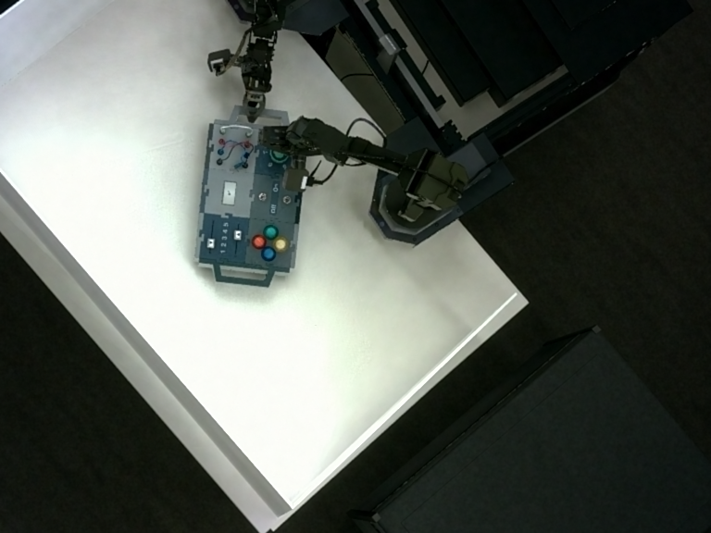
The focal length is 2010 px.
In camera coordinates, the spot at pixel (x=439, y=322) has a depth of 14.8 feet.
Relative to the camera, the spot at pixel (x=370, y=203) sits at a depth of 14.9 feet.
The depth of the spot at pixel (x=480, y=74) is 15.0 feet.
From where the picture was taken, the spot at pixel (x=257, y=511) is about 14.6 feet away.
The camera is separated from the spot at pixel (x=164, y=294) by 14.7 feet.
